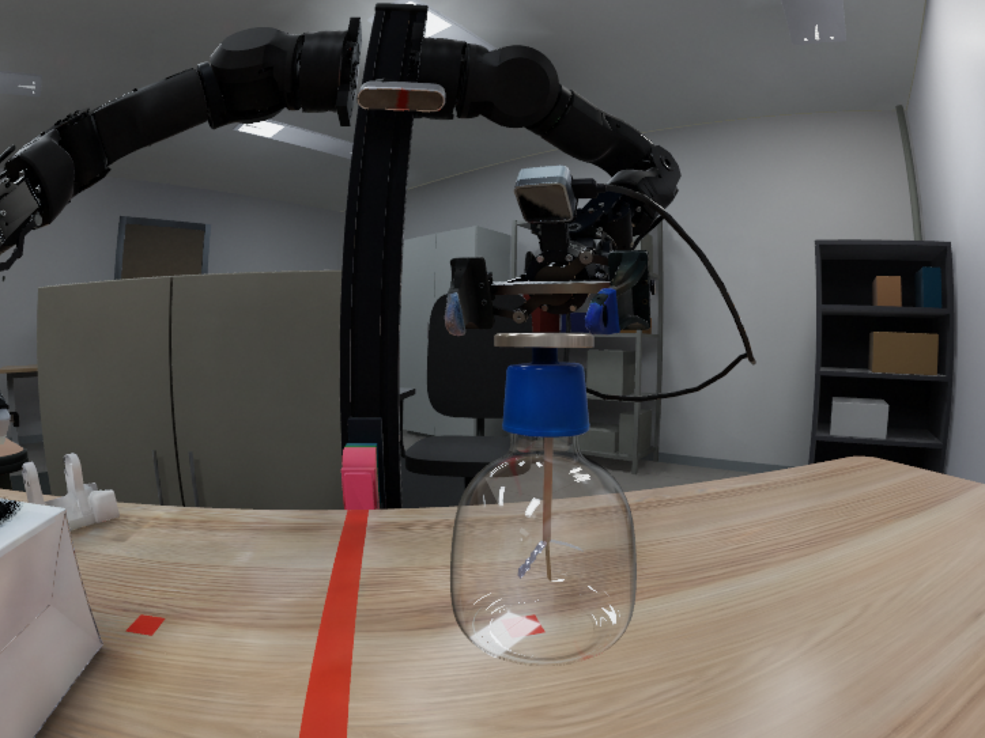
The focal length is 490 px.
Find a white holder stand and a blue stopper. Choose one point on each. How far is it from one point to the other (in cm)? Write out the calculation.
White holder stand: pixel (89, 511), depth: about 27.5 cm
Blue stopper: pixel (544, 381), depth: about 21.4 cm
Difference in the image plane: about 40.4 cm
Depth difference = 27.5 - 21.4 = 6.1 cm
Straight-line distance = sqrt(difference in the image plane^2 + depth difference^2) = sqrt(40.4^2 + 6.1^2) = 40.9 cm
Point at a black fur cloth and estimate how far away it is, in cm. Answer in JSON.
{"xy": [10, 510], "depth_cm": 11.7}
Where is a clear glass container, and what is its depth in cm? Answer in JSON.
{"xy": [533, 533], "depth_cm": 19.2}
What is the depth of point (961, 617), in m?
0.187
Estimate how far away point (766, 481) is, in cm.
50.3
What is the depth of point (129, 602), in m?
0.194
